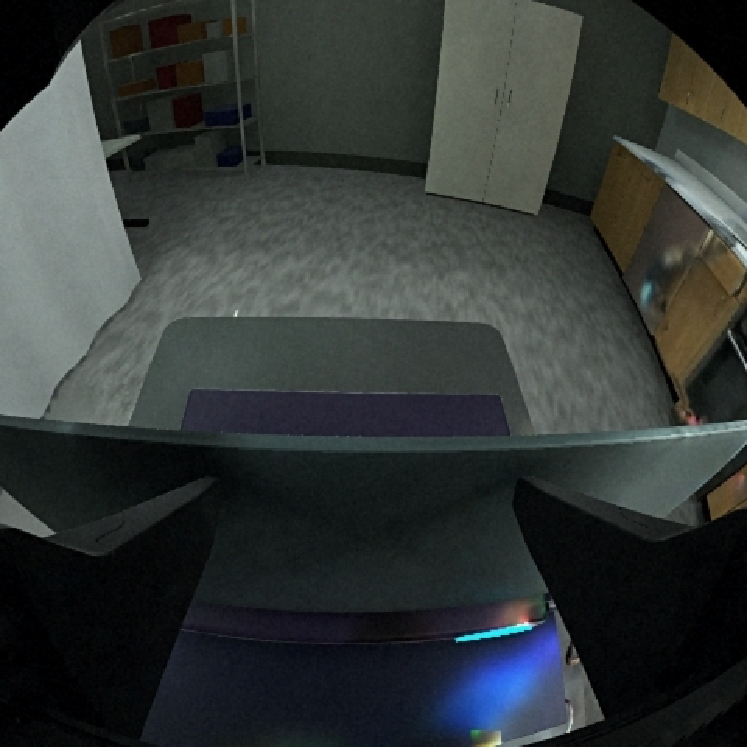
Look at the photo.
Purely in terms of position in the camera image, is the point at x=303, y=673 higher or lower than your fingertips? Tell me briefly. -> In the camera image, the point at x=303, y=673 appears lower than the fingertips.
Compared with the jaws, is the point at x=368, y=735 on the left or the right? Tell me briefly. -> The point at x=368, y=735 is positioned to the gripper's right.
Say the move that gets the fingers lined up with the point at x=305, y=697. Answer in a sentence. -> In the plane perpendicular to the gripper's axis, the tool must move to align with the point at x=305, y=697 by 0.036 meters to the left and 0.257 meters down.
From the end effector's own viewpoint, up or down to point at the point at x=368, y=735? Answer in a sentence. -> For the jaws to point directly at the point at x=368, y=735, the camera frame direction is down.
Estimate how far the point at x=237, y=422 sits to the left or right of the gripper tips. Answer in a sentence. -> The lateral offset of the point at x=237, y=422 from the gripper fingertips is 0.108 meters to the left.
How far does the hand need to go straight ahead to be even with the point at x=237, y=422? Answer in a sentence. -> Along the gripper's pointing direction, the point at x=237, y=422 lies ahead of the fingertips by 0.266 meters.
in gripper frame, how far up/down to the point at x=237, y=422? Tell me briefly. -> Shift 0.069 meters down.
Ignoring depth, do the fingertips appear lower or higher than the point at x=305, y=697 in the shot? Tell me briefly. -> In the shot, the fingertips appear higher than the point at x=305, y=697.
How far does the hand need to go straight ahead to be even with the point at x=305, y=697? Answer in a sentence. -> The remaining forward travel before the fingers are even with the point at x=305, y=697 is 0.094 meters.
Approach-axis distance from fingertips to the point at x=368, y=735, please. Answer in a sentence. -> In the gripper's forward direction, the gap from the tips to the point at x=368, y=735 measures 0.066 meters.
